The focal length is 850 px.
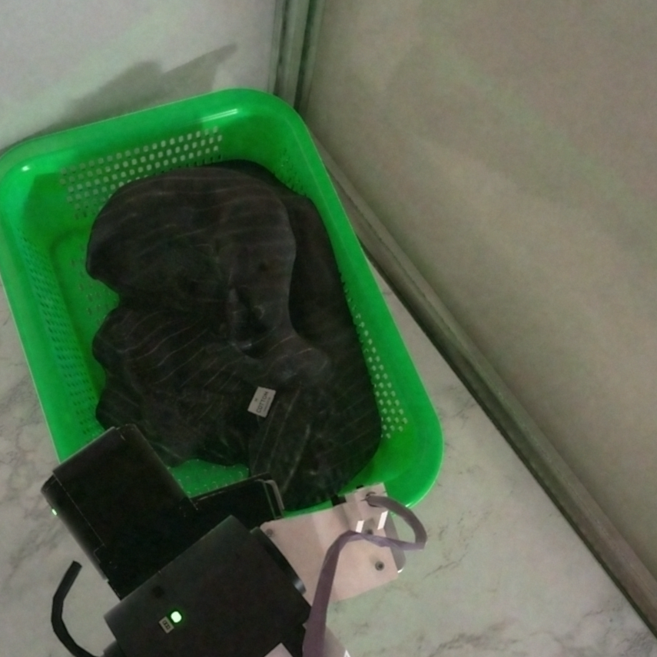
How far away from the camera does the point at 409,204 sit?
79.4 cm

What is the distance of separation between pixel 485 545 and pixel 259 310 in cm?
28.1

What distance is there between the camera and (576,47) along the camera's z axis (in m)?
0.51

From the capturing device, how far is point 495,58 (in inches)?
22.77

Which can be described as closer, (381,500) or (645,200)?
(381,500)

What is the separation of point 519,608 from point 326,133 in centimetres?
48.9

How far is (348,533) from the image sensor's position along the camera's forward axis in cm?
34.7

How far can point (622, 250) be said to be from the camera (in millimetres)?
571

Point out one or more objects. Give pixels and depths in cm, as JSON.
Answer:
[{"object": "green plastic basket", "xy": [40, 302], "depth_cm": 64.8}]

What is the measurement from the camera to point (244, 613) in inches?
12.77

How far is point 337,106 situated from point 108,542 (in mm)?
540

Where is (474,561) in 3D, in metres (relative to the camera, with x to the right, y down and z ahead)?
(0.121, 0.194, 0.703)

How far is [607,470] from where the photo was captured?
2.437 ft

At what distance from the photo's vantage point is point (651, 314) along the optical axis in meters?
0.58

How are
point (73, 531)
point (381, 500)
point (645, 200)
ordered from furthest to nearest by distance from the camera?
point (645, 200) → point (381, 500) → point (73, 531)

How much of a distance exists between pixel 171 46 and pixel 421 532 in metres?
0.47

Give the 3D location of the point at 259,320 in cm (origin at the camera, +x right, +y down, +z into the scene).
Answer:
(-5.1, -0.6, 62.9)

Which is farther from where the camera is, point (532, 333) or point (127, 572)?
point (532, 333)
